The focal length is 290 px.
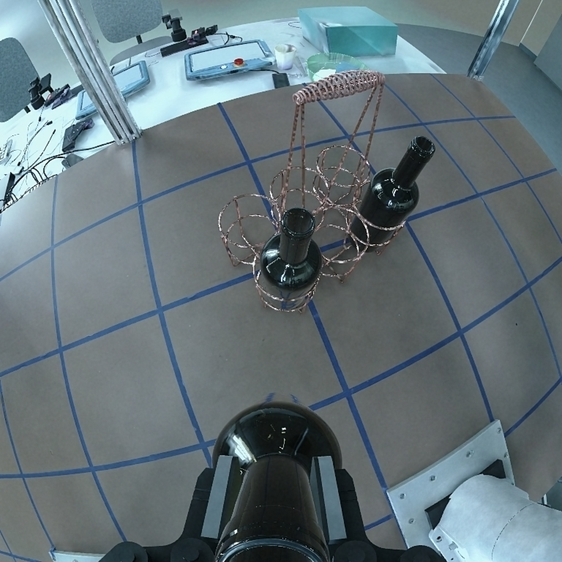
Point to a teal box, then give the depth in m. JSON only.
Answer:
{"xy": [369, 25], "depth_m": 0.712}

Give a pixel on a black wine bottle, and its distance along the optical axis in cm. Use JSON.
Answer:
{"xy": [298, 271], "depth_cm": 29.9}

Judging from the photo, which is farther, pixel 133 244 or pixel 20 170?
pixel 20 170

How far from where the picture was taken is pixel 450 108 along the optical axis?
0.650 meters

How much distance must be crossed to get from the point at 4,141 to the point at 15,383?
47.20 inches

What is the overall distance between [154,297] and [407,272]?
1.491ft

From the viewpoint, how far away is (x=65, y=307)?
0.469 meters

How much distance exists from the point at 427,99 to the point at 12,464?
1444 millimetres

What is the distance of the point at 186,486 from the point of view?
1.226ft

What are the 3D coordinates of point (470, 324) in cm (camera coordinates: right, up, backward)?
(35.3, -8.1, -45.5)

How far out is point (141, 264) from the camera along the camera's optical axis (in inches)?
19.53

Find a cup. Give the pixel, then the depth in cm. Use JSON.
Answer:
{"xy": [285, 55], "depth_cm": 74.2}

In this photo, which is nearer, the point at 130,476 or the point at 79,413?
the point at 130,476

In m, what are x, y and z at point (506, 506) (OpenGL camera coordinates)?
(0.326, -0.325, -0.232)

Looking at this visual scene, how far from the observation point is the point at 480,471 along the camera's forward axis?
35.3 cm

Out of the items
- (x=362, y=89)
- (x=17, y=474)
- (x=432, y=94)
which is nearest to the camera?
(x=362, y=89)

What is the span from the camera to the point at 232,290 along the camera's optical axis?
0.479 metres

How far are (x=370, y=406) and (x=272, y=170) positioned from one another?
475mm

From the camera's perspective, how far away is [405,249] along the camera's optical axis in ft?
1.646

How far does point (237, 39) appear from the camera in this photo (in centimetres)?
90.6

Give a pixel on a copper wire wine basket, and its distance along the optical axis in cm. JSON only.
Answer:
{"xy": [301, 99], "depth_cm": 19.3}
